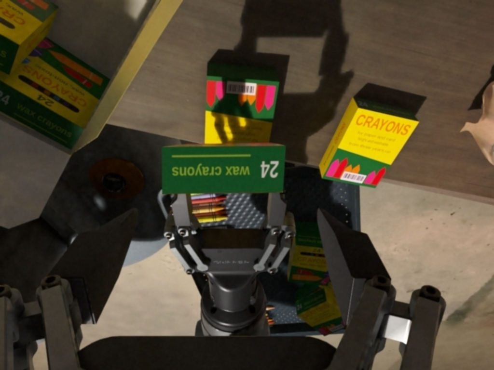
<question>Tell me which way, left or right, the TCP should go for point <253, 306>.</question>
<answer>Right.</answer>
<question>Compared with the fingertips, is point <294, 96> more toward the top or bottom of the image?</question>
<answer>Top.</answer>
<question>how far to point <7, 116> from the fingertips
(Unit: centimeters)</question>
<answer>22.5 centimeters.</answer>
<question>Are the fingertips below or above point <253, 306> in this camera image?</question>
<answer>Above.</answer>
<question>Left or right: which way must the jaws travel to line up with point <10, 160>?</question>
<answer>Left.</answer>
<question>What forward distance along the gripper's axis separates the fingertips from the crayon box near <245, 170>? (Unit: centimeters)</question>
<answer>3.0 centimeters.</answer>
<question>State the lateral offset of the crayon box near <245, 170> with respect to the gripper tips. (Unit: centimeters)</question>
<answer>Right by 0.8 centimeters.</answer>
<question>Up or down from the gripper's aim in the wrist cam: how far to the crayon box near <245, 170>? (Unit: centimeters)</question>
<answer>Up by 0.7 centimeters.</answer>
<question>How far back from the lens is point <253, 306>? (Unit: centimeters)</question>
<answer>38.6 centimeters.</answer>
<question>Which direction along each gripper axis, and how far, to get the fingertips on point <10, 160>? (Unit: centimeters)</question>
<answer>Left by 18.5 centimeters / down by 2.3 centimeters / forward by 12.2 centimeters.</answer>
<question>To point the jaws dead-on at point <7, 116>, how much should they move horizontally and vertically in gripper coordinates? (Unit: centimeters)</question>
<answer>Left by 18.3 centimeters / up by 1.1 centimeters.</answer>
